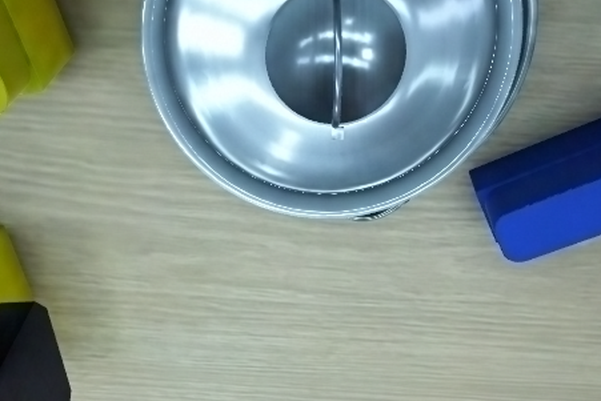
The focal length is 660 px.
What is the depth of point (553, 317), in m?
0.358
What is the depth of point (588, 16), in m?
0.262
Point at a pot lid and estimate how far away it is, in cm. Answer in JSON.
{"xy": [377, 75], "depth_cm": 21.9}
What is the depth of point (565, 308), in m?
0.354
